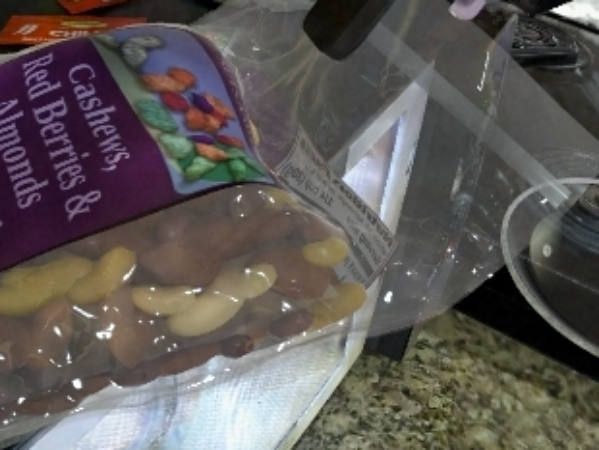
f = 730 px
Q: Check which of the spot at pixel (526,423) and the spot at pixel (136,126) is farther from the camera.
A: The spot at pixel (526,423)
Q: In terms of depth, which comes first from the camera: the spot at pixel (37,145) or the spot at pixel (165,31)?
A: The spot at pixel (37,145)
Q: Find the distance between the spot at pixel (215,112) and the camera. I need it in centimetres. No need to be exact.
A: 18 cm
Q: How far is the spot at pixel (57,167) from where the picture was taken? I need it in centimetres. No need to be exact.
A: 16 cm
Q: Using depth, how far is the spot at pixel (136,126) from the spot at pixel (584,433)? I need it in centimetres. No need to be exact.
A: 52 cm
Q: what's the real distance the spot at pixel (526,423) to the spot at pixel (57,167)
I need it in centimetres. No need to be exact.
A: 50 cm
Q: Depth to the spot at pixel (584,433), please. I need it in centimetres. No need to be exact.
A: 56 cm
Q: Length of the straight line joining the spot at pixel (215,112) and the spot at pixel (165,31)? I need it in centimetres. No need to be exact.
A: 3 cm
